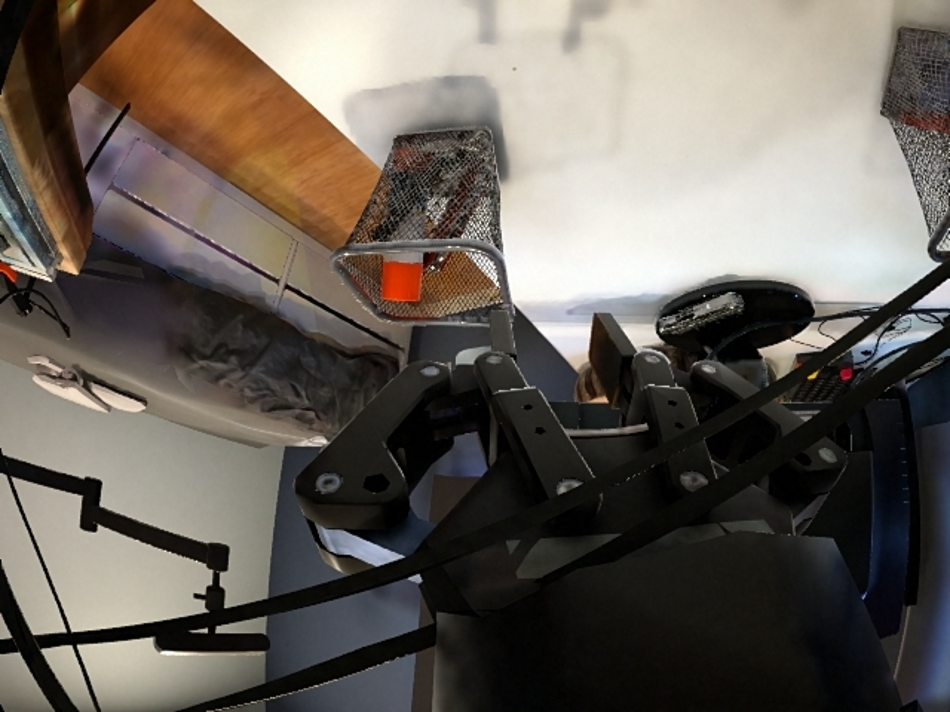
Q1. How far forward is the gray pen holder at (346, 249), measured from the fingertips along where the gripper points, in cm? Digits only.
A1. 6

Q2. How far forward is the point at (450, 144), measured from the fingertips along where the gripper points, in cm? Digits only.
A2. 12

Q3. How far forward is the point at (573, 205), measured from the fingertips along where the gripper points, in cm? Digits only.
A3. 18

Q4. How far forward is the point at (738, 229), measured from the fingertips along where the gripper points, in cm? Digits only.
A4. 17

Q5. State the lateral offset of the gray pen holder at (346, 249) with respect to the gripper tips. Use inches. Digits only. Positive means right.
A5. -4

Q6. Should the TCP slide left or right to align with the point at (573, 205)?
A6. right

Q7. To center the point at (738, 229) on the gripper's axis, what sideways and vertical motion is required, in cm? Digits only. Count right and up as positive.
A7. (20, 2)

